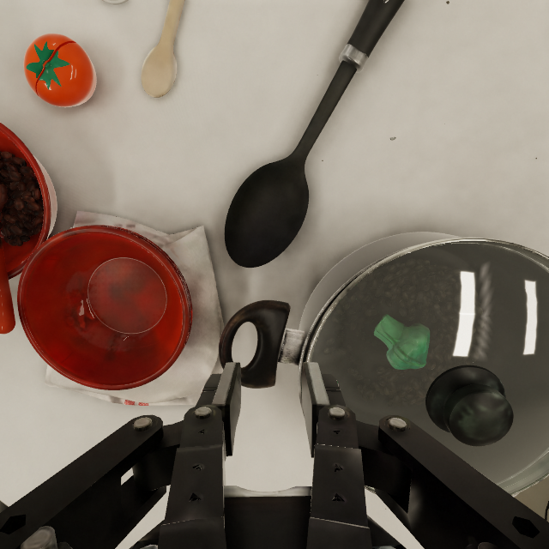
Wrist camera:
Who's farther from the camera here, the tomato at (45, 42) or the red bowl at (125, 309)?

The red bowl.

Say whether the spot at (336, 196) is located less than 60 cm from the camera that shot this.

Yep.

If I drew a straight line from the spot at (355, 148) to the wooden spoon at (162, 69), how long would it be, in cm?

Around 20.5 cm.

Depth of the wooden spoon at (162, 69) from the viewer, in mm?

Around 341 mm.

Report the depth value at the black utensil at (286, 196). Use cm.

Around 36.7 cm.

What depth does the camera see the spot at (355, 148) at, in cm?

Around 35.6 cm.

